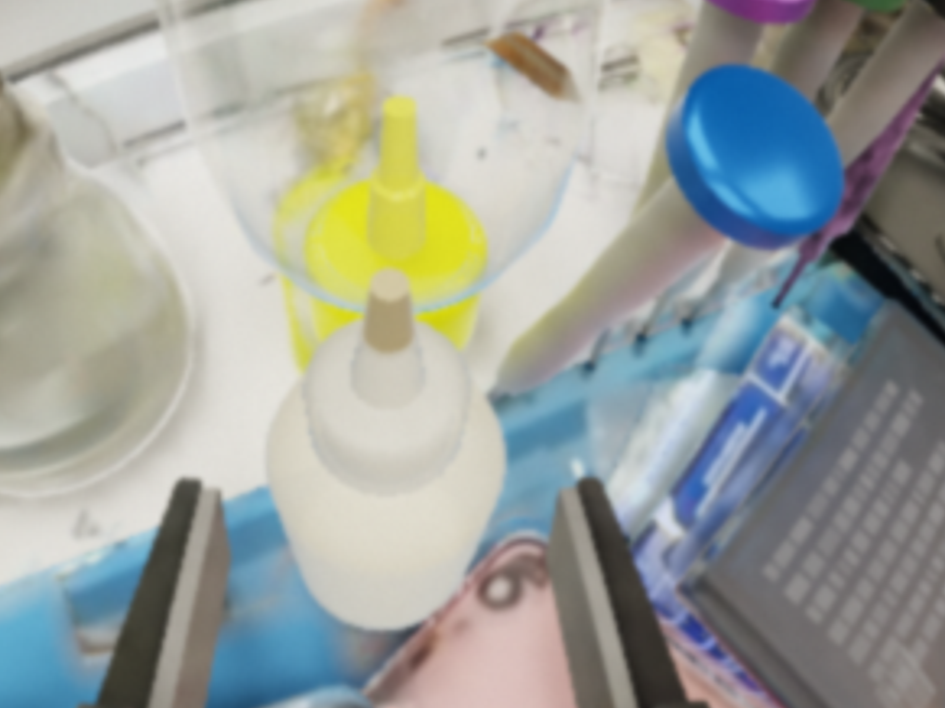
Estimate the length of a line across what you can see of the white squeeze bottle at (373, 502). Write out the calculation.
Physical span ≈ 3.2 cm
Edges: (273, 499), (493, 507)
Span in the image = √((493 - 273)² + (507 - 499)²) = 220 px
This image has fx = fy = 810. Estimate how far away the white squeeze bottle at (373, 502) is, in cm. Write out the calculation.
Distance = focal length × physical span / span in the image = 810 × 3.2 / 220 = 11.8 cm
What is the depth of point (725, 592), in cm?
13.9
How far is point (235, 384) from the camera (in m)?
0.19
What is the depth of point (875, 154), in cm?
14.5
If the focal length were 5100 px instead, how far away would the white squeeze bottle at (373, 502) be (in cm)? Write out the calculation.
Distance = focal length × physical span / span in the image = 5100 × 3.2 / 220 = 74.2 cm
